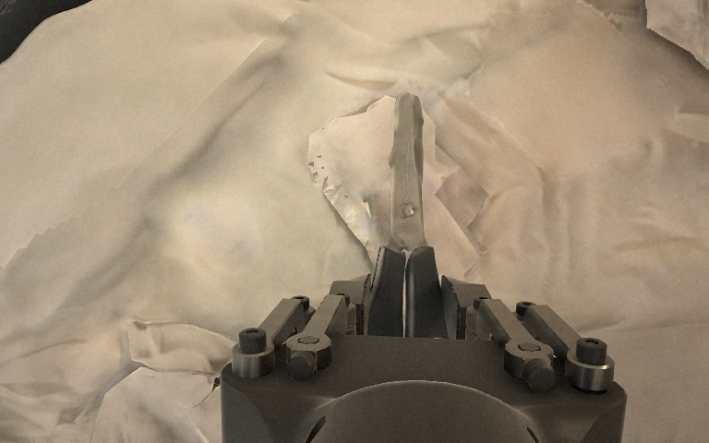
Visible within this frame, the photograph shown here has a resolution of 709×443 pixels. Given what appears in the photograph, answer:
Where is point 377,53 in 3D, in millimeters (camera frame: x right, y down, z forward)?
(11, -85, 280)

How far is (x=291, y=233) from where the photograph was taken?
29.2cm

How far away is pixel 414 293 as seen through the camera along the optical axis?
0.234 meters

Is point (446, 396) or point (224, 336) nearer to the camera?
point (446, 396)

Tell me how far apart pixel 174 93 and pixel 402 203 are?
12.5 cm

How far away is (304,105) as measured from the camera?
0.943ft

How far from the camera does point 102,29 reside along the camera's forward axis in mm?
271

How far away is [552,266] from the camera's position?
0.293m

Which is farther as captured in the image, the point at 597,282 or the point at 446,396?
the point at 597,282

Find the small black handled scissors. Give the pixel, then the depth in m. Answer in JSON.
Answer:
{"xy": [409, 210], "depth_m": 0.236}

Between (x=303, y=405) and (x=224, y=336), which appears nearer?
(x=303, y=405)

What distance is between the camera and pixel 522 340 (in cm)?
13.4

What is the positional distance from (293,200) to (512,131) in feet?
0.405

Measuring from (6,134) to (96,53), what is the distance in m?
0.068

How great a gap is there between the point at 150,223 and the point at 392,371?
0.669 ft

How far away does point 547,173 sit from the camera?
0.295 metres

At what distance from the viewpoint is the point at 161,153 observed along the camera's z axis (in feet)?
0.915

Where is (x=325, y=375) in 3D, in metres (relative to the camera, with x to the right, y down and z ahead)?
(-0.007, 0.036, 0.129)
